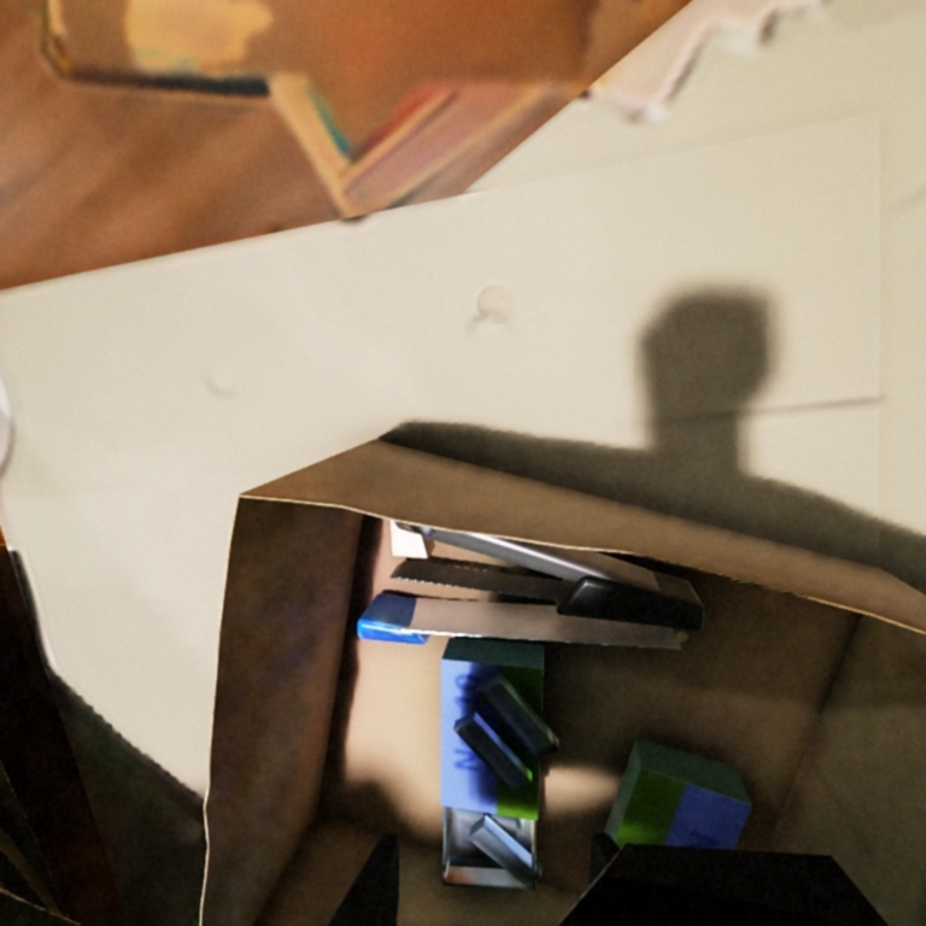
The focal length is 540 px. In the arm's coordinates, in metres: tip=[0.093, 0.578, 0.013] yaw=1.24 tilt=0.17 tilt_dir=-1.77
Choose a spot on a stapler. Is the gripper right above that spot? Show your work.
Stapler: at (654, 605)
Going straight down, the gripper lands at: (511, 720)
Offset right in the image ≈ 0.036 m
Offset up in the image ≈ 0.037 m
Image right, in the arm's axes = (cos(yaw), sin(yaw)) = (cos(1.24), sin(1.24)) = (0.325, 0.946)
Image up, in the arm's axes = (-sin(yaw), cos(yaw)) = (-0.946, 0.325)
Move = offset right * image right + offset up * image up = 0.036 * (0.325, 0.946) + 0.037 * (-0.946, 0.325) = (-0.023, 0.046) m
New position = tip + move = (0.093, 0.578) + (-0.023, 0.046) = (0.070, 0.624) m
Length of the move = sqrt((-0.023)^2 + 0.046^2) = 0.051 m
Lined up (within 0.02 m)? 0.051 >= 0.02, so no
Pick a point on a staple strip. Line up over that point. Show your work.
Staple strip: at (492, 838)
Going straight down, the gripper lands at: (511, 720)
Offset right in the image ≈ -0.005 m
Offset up in the image ≈ -0.049 m
Image right, in the arm's axes = (cos(yaw), sin(yaw)) = (cos(1.24), sin(1.24)) = (0.325, 0.946)
Image up, in the arm's axes = (-sin(yaw), cos(yaw)) = (-0.946, 0.325)
Move = offset right * image right + offset up * image up = -0.005 * (0.325, 0.946) + (-0.049) * (-0.946, 0.325) = (0.045, -0.021) m
New position = tip + move = (0.093, 0.578) + (0.045, -0.021) = (0.138, 0.557) m
Length of the move = sqrt(0.045^2 + (-0.021)^2) = 0.050 m
Lined up before the move (within 0.02 m)? 0.050 >= 0.02, so no
